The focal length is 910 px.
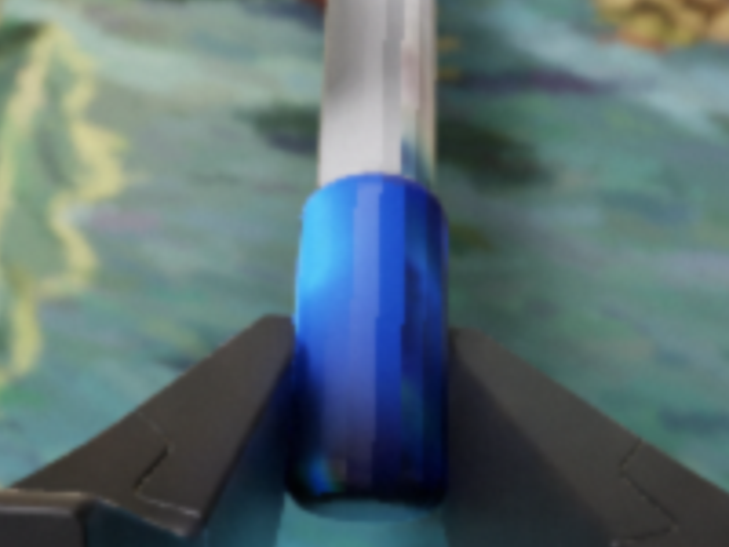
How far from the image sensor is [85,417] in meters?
0.134

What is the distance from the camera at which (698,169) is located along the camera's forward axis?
14.9 cm

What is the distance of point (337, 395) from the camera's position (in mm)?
92

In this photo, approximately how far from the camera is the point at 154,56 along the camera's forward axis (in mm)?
145

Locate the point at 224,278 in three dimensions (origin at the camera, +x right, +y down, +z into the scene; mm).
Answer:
(-22, 1, 139)

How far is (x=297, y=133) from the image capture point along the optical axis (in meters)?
0.145

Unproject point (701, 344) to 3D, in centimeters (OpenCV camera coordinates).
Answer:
(5.1, 1.2, 14.3)

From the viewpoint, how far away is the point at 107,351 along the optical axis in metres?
0.136

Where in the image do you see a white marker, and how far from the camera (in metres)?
(362, 30), 0.114 metres

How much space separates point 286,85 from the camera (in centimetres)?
14.6

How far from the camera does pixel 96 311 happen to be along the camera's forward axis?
0.449ft
